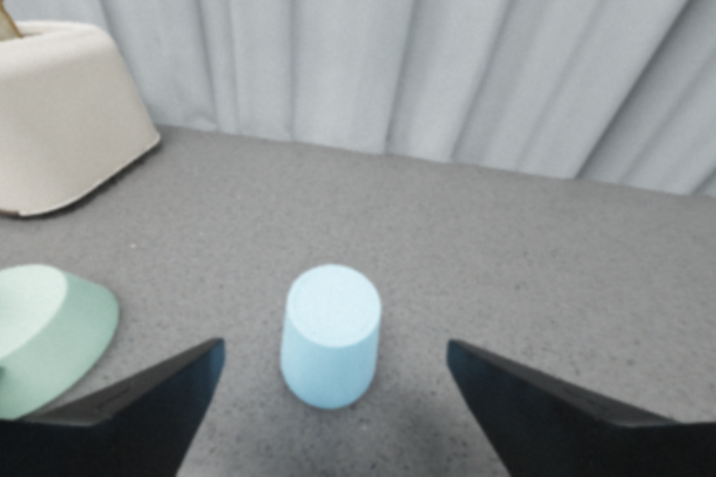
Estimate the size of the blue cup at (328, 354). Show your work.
Real span: about 9.7 cm
Edge pixels: (322, 406), (339, 266)
Apparent span = sqrt((339 - 322)^2 + (406 - 266)^2) = 141 px
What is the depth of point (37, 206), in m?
0.31
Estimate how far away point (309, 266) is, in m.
0.28
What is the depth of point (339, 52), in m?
0.39
